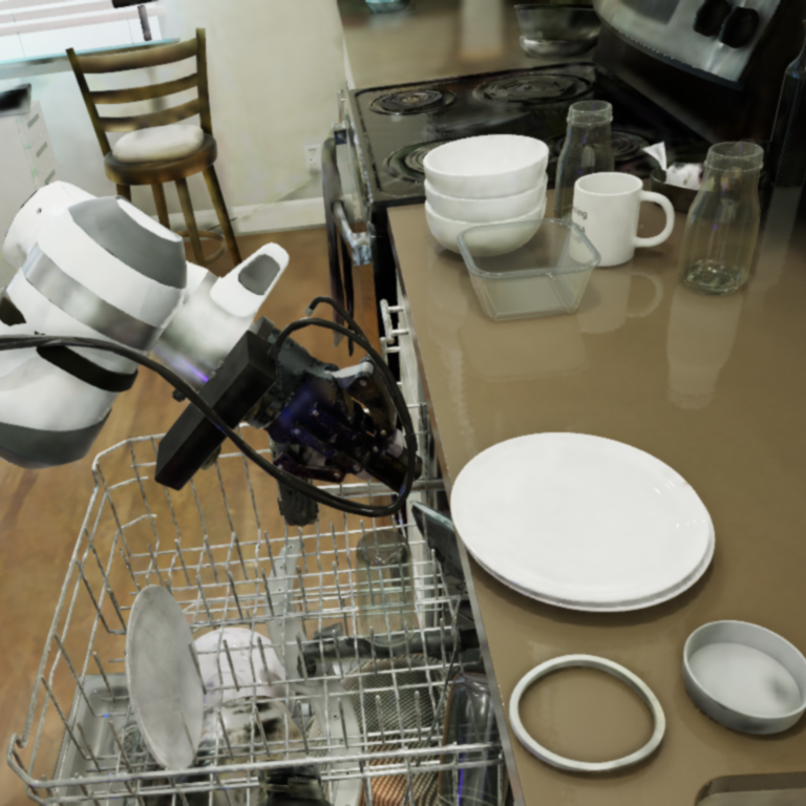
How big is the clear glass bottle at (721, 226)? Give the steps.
True size ≈ 17.4 cm
Edge pixels: (708, 294), (738, 141)
Apparent size = √((738 − 708)² + (294 − 141)²) = 156 px
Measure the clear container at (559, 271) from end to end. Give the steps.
True size ≈ 14.6 cm
Edge pixels: (470, 275), (600, 261)
Apparent size = √((600 − 470)² + (275 − 261)²) = 131 px
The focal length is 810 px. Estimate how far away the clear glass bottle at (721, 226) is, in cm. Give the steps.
Depth = focal length × true size / apparent size = 810 × 17.4 / 156 = 90.3 cm
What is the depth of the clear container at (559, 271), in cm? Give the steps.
Depth = focal length × true size / apparent size = 810 × 14.6 / 131 = 90.3 cm
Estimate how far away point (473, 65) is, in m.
2.017
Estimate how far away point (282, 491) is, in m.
1.166
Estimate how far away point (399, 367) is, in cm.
150.4
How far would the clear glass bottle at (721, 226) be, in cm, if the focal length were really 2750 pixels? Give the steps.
Depth = focal length × true size / apparent size = 2750 × 17.4 / 156 = 306.7 cm
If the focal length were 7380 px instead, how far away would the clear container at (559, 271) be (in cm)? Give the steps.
Depth = focal length × true size / apparent size = 7380 × 14.6 / 131 = 822.5 cm
